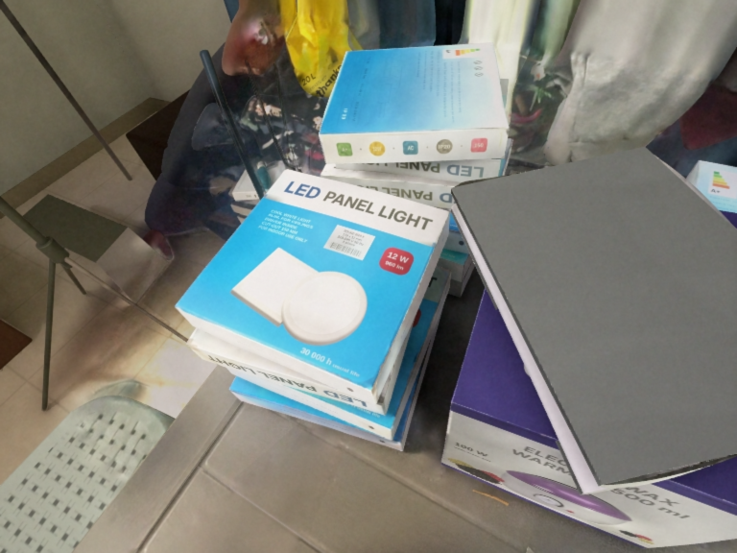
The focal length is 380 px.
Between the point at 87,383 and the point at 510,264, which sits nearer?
the point at 510,264

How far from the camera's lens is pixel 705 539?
22.4cm

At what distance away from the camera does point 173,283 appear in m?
1.440

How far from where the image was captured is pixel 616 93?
1.808ft

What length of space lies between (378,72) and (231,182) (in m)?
1.044

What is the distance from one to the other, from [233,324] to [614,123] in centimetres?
65.6

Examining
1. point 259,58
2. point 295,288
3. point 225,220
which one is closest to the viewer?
point 295,288

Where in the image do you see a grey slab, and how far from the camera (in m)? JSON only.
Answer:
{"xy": [641, 406], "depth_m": 0.184}

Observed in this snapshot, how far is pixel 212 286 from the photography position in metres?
0.324

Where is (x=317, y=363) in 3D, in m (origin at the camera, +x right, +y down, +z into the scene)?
(-0.037, 0.063, 0.281)

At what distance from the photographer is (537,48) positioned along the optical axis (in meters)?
0.696

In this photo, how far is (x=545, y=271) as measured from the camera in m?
0.238

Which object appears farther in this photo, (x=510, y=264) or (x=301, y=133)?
(x=301, y=133)

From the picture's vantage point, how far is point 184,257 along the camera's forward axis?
4.978 feet

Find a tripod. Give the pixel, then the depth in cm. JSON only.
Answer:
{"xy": [53, 247], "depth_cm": 93.0}

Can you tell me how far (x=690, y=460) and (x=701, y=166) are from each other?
1.374 ft

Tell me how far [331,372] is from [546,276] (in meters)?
0.157

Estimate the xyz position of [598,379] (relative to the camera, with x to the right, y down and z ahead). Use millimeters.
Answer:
(116, 52, 194)

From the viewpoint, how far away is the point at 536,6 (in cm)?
63.0
